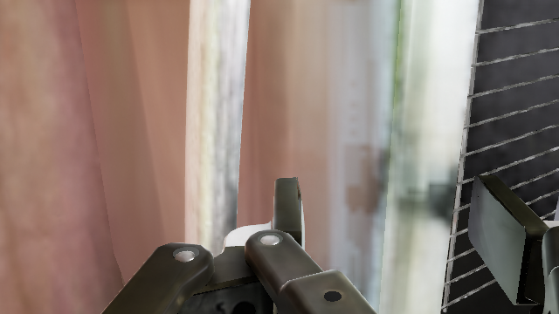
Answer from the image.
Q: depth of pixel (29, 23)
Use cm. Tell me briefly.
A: Pixel (29, 23) has a depth from the camera of 85.2 cm.
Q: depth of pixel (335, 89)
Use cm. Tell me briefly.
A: Pixel (335, 89) has a depth from the camera of 16.6 cm.
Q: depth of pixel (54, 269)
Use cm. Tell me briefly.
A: Pixel (54, 269) has a depth from the camera of 100.0 cm.
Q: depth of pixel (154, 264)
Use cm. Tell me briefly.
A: Pixel (154, 264) has a depth from the camera of 11.2 cm.
